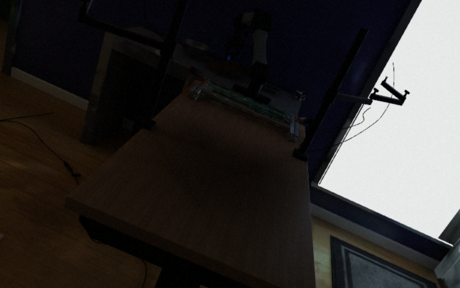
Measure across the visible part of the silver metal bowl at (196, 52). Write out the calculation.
True size ≈ 16.4 cm
Opposite edges: (182, 44), (207, 54)
Apparent size = √((207 - 182)² + (54 - 44)²) = 27 px
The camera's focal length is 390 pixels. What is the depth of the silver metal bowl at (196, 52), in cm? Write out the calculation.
Depth = focal length · true size / apparent size = 390 · 16.4 / 27 = 236.9 cm
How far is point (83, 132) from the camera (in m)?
2.514
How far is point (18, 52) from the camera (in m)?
2.931
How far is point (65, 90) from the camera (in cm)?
295.5
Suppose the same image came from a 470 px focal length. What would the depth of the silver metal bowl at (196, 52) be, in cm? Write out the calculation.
Depth = focal length · true size / apparent size = 470 · 16.4 / 27 = 285.5 cm
